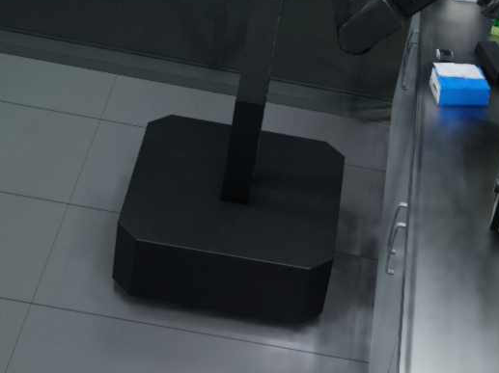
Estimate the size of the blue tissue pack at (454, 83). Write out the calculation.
Actual span ≈ 15.3 cm
Endpoints: (429, 83), (488, 83)
Apparent span = 488 − 429 = 59 px
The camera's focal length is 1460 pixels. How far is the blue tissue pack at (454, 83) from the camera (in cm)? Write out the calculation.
Depth = focal length × actual span / apparent span = 1460 × 15.3 / 59 = 378.6 cm
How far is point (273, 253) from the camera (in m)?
4.037
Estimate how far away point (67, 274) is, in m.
4.189
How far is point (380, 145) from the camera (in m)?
4.978
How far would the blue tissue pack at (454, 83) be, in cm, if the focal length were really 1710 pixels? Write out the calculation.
Depth = focal length × actual span / apparent span = 1710 × 15.3 / 59 = 443.4 cm
